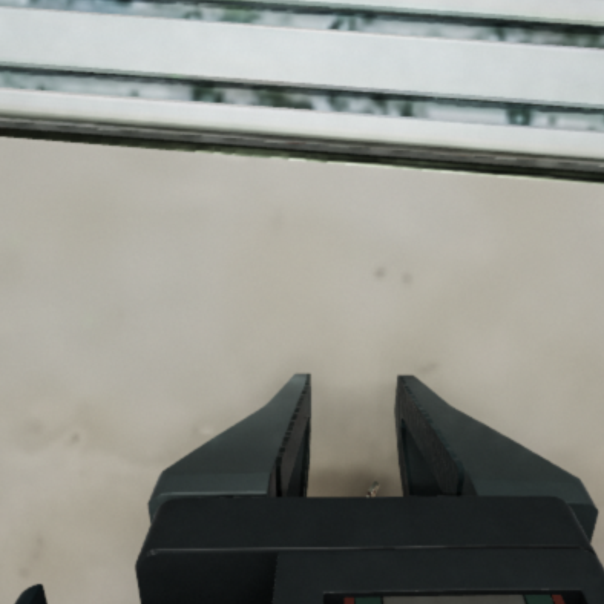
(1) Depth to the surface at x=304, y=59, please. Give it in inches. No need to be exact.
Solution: 7 inches
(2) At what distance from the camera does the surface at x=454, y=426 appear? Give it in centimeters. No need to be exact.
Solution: 11 centimeters
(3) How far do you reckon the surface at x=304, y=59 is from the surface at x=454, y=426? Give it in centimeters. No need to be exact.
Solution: 13 centimeters
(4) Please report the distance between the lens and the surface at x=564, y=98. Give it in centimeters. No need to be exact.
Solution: 17 centimeters
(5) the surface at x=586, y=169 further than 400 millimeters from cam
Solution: No
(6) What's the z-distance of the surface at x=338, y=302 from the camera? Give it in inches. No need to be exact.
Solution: 7 inches
